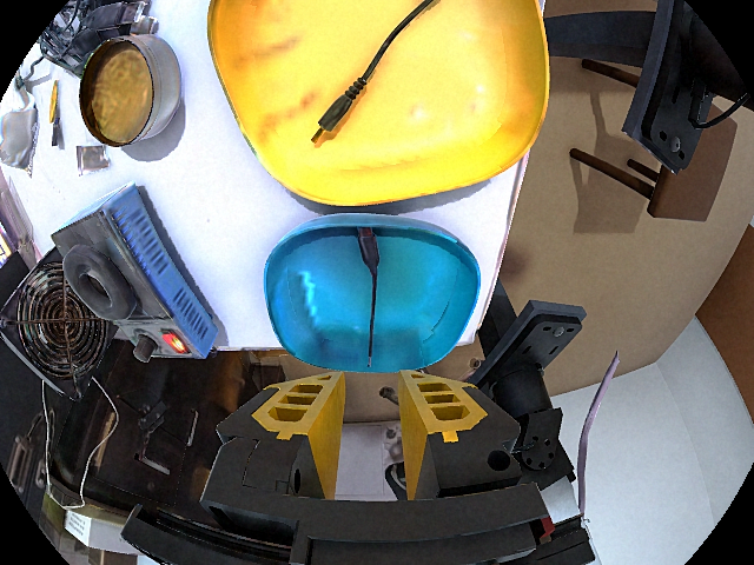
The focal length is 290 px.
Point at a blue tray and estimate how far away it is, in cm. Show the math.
Location: (422, 290)
Edge pixels: (264, 287), (478, 299)
Span in pixels = sqrt((478 - 264)**2 + (299 - 287)**2) = 214 px
Actual span ~ 14.3 cm
Distance = focal length * actual span / span in pixels = 290 * 14.3 / 214 = 19.4 cm
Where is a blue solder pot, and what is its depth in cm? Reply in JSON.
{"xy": [112, 283], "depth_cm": 13.2}
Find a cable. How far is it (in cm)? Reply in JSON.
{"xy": [366, 236], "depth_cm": 17.3}
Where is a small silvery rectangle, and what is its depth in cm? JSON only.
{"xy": [88, 155], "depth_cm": 12.1}
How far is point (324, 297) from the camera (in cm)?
21.9
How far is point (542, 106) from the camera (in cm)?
10.1
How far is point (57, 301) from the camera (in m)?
0.154
